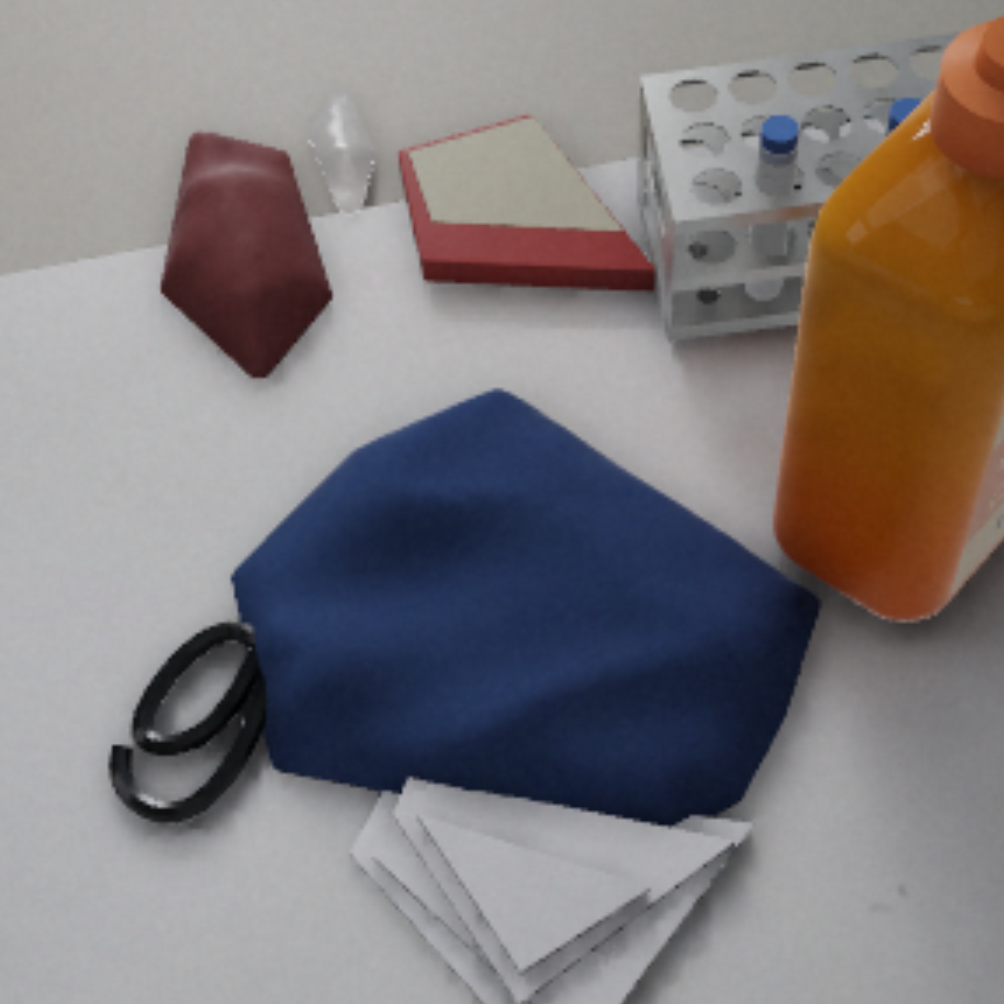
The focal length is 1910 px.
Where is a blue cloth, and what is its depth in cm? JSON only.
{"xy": [508, 575], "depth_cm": 75.8}
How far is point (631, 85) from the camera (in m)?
0.939
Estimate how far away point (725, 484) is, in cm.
79.7
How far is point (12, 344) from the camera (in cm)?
89.3
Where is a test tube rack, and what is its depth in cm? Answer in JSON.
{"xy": [673, 176], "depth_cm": 79.2}
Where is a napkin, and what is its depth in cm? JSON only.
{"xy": [617, 960], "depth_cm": 68.2}
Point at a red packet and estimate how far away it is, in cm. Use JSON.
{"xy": [561, 229], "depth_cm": 86.8}
